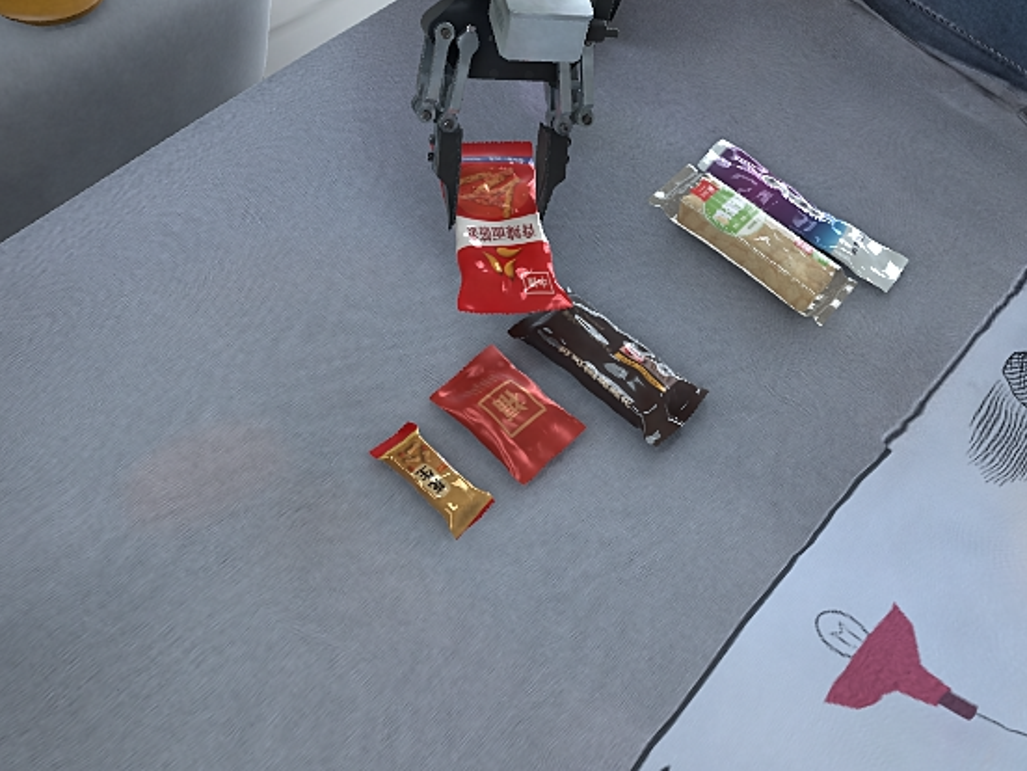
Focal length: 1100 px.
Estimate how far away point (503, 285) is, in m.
0.609
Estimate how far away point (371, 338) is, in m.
0.657
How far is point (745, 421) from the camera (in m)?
0.682
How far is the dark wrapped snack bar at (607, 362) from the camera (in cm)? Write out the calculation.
True size: about 4.6 cm
Edges: (586, 391), (629, 335)
Apparent size = sqrt((629 - 586)^2 + (391 - 335)^2) = 71 px
Depth = focal length * true size / apparent size = 1100 * 4.6 / 71 = 71.3 cm
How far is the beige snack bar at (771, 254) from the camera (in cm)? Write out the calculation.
True size: about 14.4 cm
Edges: (669, 180), (838, 303)
Apparent size = sqrt((838 - 669)^2 + (303 - 180)^2) = 209 px
Depth = focal length * true size / apparent size = 1100 * 14.4 / 209 = 75.8 cm
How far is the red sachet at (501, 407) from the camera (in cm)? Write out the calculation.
True size: about 7.6 cm
Edges: (462, 370), (554, 456)
Apparent size = sqrt((554 - 462)^2 + (456 - 370)^2) = 126 px
Depth = focal length * true size / apparent size = 1100 * 7.6 / 126 = 66.3 cm
